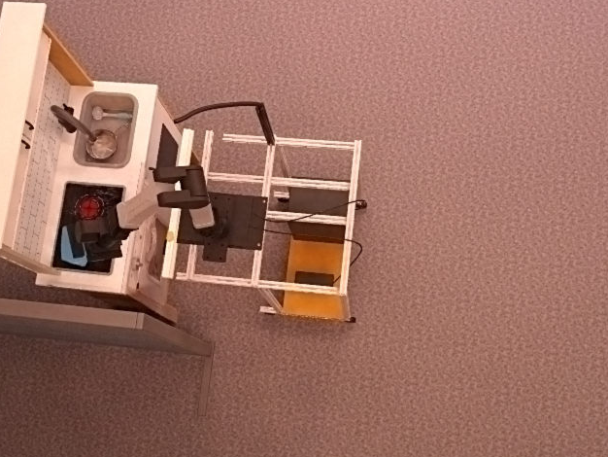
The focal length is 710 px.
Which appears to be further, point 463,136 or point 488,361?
point 463,136

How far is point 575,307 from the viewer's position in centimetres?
259.0

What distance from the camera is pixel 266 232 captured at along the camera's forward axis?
2754 millimetres

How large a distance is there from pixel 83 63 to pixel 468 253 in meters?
1.751

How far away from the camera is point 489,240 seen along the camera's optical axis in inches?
105.42

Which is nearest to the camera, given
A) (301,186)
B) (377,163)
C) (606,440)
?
(301,186)

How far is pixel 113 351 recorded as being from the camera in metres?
2.682

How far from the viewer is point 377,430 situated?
2.531m

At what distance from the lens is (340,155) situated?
2.812m

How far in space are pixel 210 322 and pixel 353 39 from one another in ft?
4.142

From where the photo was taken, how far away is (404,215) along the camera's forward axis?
272.9cm

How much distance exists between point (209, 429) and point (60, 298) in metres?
0.782

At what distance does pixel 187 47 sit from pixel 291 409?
1528 millimetres

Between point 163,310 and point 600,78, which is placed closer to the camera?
point 163,310

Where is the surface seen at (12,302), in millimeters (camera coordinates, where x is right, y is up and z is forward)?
(-772, -196, 1850)

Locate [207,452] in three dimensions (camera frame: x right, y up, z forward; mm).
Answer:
(-355, -822, 2556)

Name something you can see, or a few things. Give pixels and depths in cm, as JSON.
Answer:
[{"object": "silver metal pot", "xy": [96, 151], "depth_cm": 226.8}]

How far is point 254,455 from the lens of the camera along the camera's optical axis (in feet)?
8.335
